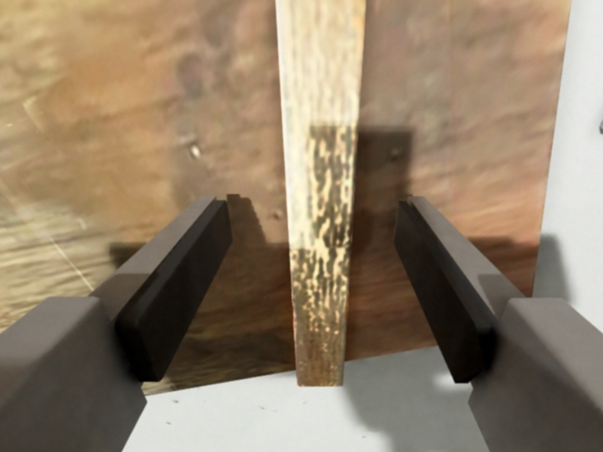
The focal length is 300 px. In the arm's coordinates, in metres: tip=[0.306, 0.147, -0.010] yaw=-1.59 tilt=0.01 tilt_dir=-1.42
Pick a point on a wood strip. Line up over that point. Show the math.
Wood strip: pixel (313, 49)
Spot straight below the gripper: (312, 204)
Gap right in the image ≈ 0.000 m
Gap up in the image ≈ 0.039 m
Image right, in the arm's axes = (cos(yaw), sin(yaw)) = (cos(-1.59), sin(-1.59)) = (-0.019, -1.000)
Image up, in the arm's axes = (-sin(yaw), cos(yaw)) = (1.000, -0.019)
Move = gap right × image right + gap up × image up = 0.000 × (-0.019, -1.000) + 0.039 × (1.000, -0.019) = (0.039, -0.001) m
Target = tip + move = (0.306, 0.147) + (0.039, -0.001) = (0.345, 0.146) m
Distance to move = √(0.039² + (-0.001)²) = 0.039 m
Lined up already (within 0.02 m)? 0.039 ≥ 0.02, so no
